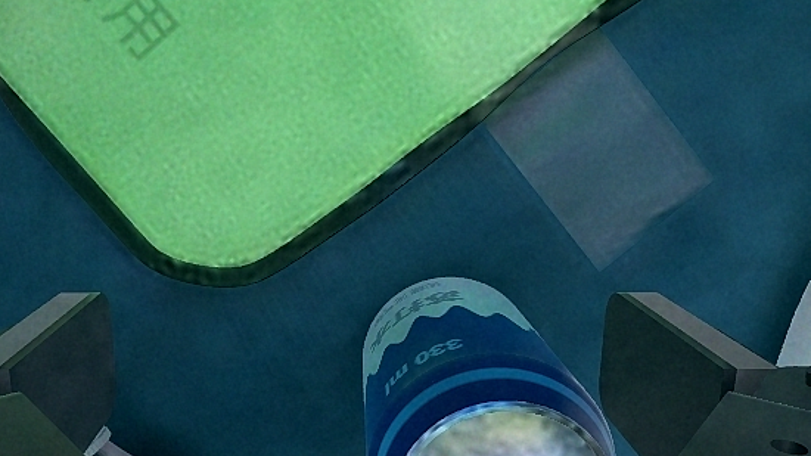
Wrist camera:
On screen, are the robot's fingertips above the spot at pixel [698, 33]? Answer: no
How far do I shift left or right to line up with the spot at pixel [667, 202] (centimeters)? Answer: right by 12.1
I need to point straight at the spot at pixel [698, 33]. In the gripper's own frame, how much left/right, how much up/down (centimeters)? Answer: right by 12.6, then up by 6.4
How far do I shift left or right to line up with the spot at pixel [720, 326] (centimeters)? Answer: right by 14.7
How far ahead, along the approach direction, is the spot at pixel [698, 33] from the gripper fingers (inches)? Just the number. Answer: 5.7
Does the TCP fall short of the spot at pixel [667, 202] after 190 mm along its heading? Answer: no
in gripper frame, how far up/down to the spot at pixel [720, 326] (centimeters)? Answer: down by 4.6
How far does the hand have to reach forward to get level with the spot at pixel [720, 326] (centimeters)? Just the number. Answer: 14.3
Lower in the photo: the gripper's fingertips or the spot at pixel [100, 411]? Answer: the spot at pixel [100, 411]
